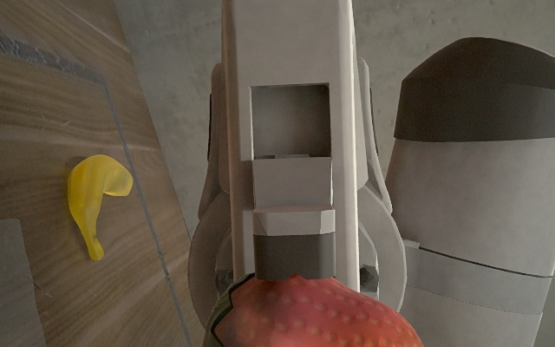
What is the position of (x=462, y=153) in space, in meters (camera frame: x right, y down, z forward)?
(0.089, -0.009, 0.310)

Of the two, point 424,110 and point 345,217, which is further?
point 424,110

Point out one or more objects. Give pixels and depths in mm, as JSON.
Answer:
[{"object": "yellow banana", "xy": [89, 196], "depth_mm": 578}]

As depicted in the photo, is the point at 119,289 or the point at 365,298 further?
the point at 119,289

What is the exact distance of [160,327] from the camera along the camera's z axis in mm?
750

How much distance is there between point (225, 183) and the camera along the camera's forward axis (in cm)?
24.6

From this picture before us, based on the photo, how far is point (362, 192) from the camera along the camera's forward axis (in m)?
0.257

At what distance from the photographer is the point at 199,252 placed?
0.259m

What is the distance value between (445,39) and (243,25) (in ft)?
3.139

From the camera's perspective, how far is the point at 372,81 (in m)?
1.078

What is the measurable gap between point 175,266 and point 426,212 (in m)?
0.644

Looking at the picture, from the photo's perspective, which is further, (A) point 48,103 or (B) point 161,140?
(B) point 161,140

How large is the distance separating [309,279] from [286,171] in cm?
3.3

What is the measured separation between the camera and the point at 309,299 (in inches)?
5.41

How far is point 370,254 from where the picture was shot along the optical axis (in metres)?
0.240

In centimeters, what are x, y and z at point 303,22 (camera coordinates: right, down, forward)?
(0.7, -4.2, 18.1)

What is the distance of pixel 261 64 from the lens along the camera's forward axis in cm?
18.1

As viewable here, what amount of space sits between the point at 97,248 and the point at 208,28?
1.932ft
